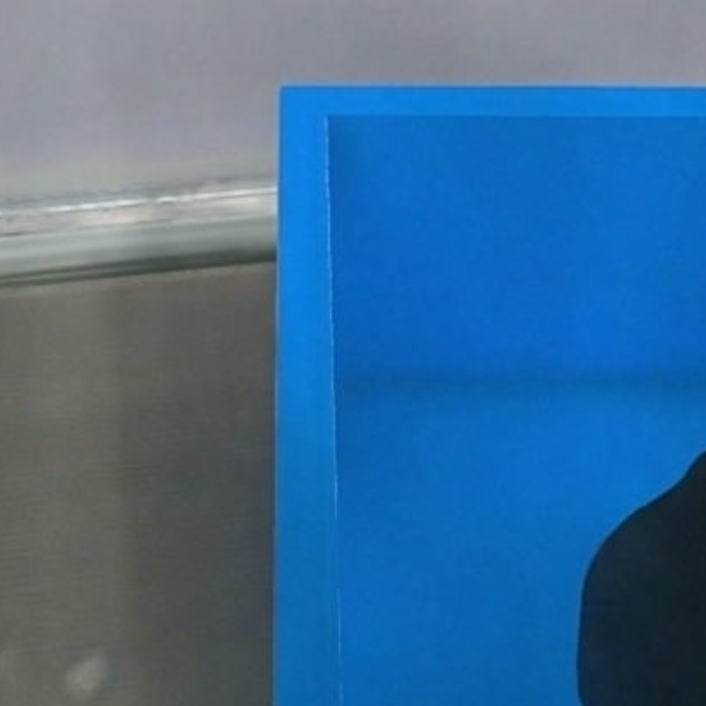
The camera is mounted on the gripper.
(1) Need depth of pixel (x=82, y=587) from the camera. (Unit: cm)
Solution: The camera is 26.5 centimetres from pixel (x=82, y=587).
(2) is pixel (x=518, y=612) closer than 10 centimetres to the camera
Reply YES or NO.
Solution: NO
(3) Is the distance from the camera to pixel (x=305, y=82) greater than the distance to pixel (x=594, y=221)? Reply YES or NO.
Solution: YES
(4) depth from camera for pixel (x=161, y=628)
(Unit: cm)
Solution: Approximately 26.2 centimetres.
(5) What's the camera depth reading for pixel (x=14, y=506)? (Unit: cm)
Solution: Around 27.3 centimetres.
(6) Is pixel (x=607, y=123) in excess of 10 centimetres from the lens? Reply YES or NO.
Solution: YES
